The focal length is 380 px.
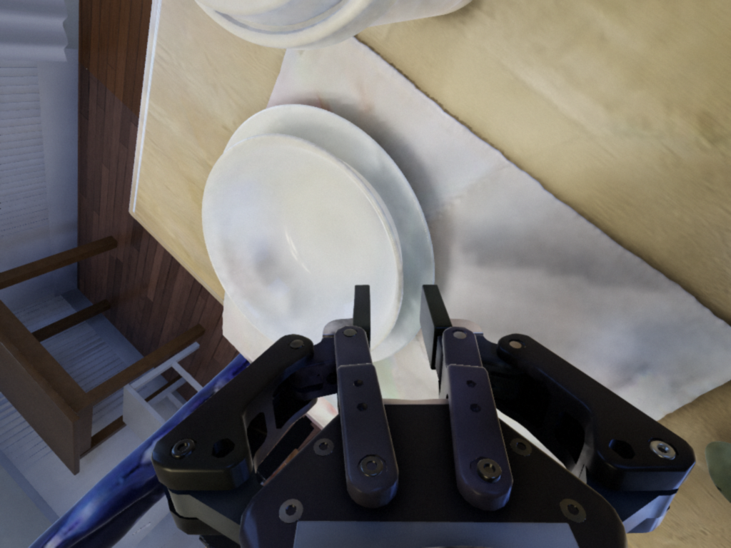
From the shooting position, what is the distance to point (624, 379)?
199 millimetres

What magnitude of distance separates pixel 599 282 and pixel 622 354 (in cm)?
4.1

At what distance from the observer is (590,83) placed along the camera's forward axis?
0.158 metres

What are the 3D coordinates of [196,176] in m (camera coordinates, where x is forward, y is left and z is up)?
(0.305, 0.134, 0.078)

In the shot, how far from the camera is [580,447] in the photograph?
118 millimetres

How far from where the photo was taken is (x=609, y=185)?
6.68 inches

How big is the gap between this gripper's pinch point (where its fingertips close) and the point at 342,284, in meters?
0.084

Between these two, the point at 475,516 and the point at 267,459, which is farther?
the point at 267,459

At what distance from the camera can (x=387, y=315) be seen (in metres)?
0.207

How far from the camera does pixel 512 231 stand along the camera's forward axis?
0.196 metres

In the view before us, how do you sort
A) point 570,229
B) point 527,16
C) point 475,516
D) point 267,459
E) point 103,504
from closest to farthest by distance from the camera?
1. point 475,516
2. point 527,16
3. point 570,229
4. point 103,504
5. point 267,459

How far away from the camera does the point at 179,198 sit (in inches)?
12.92

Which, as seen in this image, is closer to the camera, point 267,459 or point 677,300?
point 677,300

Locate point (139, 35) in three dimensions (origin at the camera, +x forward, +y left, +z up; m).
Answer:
(1.499, 0.883, 0.933)

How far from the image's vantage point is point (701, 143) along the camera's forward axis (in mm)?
149

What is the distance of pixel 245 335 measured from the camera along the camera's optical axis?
0.355 metres

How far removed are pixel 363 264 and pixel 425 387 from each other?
0.100 m

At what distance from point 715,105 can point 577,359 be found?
12.7 centimetres

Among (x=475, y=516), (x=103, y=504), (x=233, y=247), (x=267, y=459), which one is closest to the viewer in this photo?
(x=475, y=516)

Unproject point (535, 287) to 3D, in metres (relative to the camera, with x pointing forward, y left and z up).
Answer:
(0.202, -0.090, -0.007)

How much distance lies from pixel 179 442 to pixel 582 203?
0.184m

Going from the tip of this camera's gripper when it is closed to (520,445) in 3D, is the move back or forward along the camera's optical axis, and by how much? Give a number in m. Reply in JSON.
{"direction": "back", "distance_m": 0.086}

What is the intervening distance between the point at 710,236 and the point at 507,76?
0.357 ft

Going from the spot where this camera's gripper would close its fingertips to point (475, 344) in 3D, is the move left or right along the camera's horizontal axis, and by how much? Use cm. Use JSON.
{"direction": "right", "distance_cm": 2.4}

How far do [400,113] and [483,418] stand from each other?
6.23 inches

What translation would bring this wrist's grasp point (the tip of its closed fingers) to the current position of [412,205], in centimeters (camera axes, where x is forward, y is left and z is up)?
(0.9, -1.0, 4.8)

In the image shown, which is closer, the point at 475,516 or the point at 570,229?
the point at 475,516
